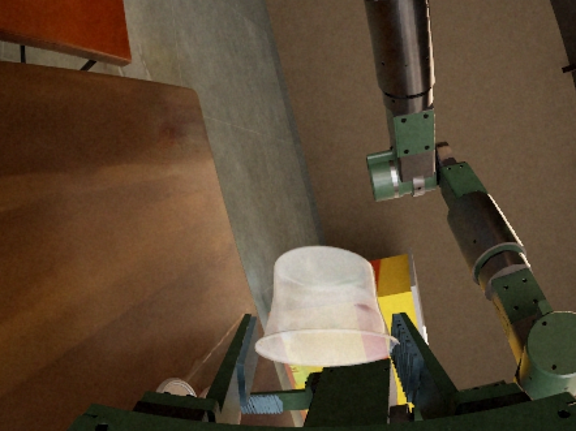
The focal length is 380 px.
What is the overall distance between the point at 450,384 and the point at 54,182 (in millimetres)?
305

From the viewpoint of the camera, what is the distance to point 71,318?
0.266 m

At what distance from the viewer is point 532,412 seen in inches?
3.46

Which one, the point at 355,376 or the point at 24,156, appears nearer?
the point at 24,156

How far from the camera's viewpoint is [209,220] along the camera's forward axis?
0.511 m

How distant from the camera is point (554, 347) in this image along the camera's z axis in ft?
0.654

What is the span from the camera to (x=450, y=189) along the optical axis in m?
0.419

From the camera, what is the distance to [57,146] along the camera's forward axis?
0.282m

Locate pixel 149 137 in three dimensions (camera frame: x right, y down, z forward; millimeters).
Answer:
(-159, -87, 412)

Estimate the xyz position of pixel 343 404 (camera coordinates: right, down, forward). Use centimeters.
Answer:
(4.6, 16.6, 30.6)

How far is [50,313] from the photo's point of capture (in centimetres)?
24.7

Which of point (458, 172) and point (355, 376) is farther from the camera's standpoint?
point (458, 172)

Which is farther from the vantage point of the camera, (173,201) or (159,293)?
(173,201)

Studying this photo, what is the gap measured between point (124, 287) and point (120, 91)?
0.204m

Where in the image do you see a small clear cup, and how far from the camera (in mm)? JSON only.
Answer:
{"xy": [319, 333], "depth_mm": 213}

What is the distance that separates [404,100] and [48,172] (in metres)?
0.354

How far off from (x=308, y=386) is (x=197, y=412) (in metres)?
0.274

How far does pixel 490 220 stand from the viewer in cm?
34.0
